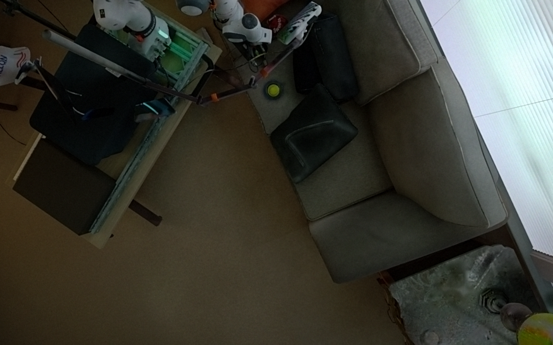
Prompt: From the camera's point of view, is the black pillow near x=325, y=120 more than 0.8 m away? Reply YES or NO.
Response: YES

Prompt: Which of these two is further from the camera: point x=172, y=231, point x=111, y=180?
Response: point x=172, y=231

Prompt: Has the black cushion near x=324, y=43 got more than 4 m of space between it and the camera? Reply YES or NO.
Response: NO

